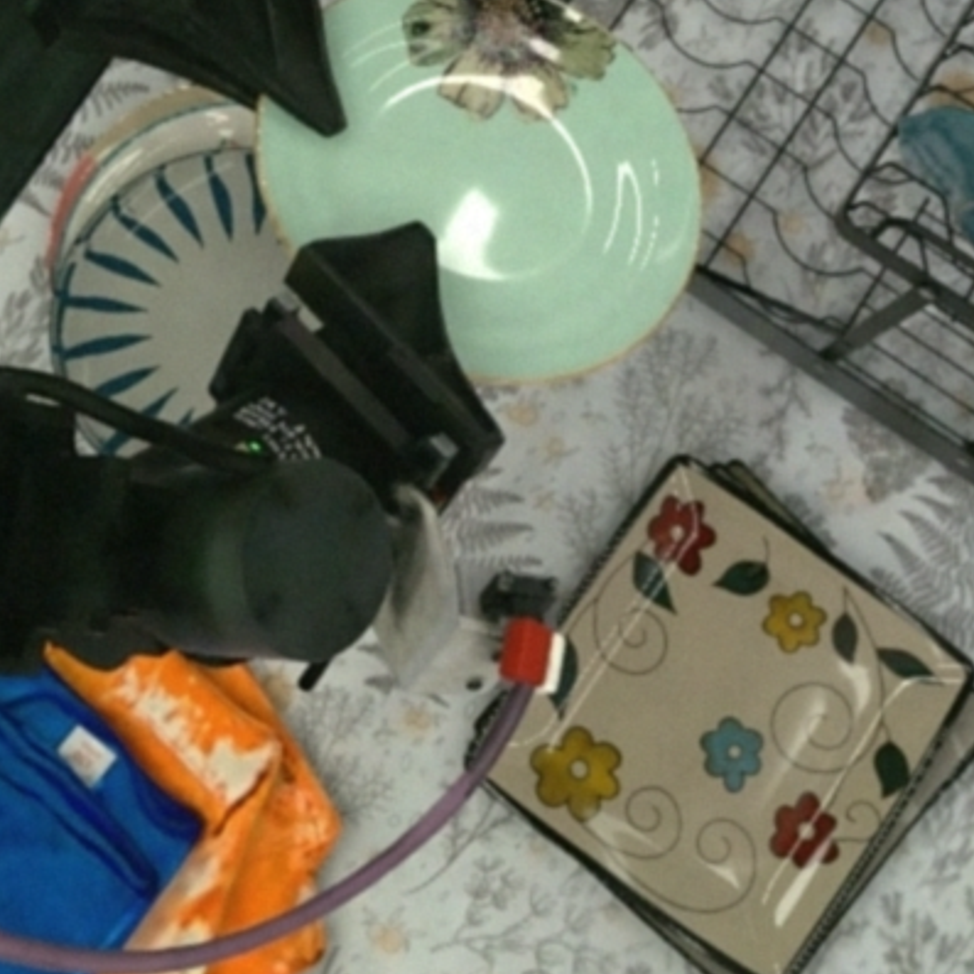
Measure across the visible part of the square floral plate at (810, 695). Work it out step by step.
True span ≈ 21.6 cm
Edge pixels: (611, 887), (841, 559)
Span in pixels = √((841 - 611)² + (887 - 559)²) = 401 px
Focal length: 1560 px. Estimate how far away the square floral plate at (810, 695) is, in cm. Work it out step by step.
Distance from the camera = focal length · true span / span in pixels = 1560 · 21.6 / 401 = 84.0 cm
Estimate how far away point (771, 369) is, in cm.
93.8
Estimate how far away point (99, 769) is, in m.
0.792
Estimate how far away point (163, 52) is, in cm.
63.6
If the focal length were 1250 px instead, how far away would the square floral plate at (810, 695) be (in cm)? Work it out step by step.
Distance from the camera = focal length · true span / span in pixels = 1250 · 21.6 / 401 = 67.3 cm
